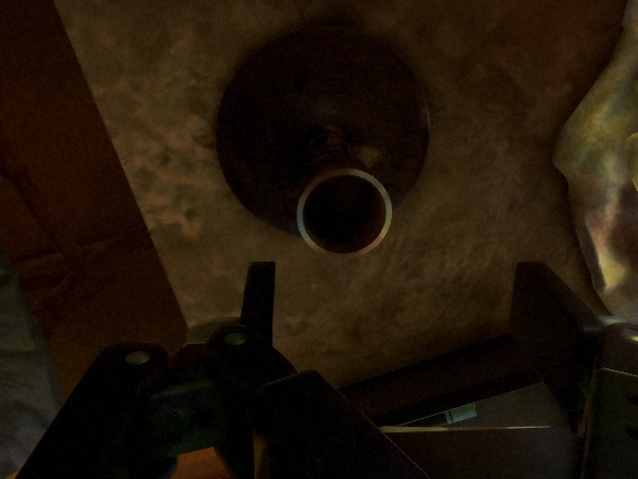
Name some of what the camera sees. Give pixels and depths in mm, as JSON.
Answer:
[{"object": "dark candle holder", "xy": [318, 93], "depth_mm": 251}]

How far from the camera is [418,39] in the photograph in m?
0.26

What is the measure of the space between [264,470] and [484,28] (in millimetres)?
216

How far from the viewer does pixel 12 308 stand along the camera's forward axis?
16.86 inches

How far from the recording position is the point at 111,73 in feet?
0.84

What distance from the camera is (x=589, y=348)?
0.13 m

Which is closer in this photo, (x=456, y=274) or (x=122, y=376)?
(x=122, y=376)

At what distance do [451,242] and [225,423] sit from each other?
0.20m

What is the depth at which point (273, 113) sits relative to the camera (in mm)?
254

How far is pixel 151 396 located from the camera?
110 millimetres

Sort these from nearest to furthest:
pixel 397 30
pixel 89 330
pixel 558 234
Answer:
1. pixel 397 30
2. pixel 558 234
3. pixel 89 330

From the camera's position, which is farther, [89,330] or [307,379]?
[89,330]

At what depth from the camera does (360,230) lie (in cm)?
20.5

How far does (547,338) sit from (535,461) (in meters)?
0.06

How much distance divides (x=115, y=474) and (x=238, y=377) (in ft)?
0.08

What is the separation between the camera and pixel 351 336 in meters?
0.32

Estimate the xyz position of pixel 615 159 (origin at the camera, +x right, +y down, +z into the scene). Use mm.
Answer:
(124, -34, 262)

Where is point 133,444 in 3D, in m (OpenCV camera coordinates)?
(-0.036, 0.039, 0.117)
